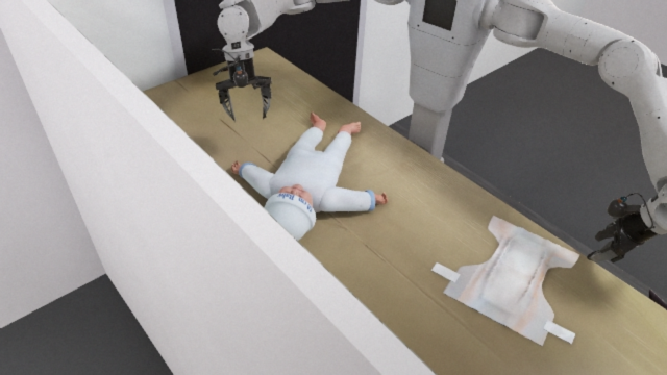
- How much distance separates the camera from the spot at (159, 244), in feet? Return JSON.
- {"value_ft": 3.3}
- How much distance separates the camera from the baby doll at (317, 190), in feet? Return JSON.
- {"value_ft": 4.4}
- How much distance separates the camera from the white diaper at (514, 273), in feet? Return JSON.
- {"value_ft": 4.1}
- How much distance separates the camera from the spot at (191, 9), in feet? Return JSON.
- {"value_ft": 5.7}
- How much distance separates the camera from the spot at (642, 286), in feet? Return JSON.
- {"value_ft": 7.2}
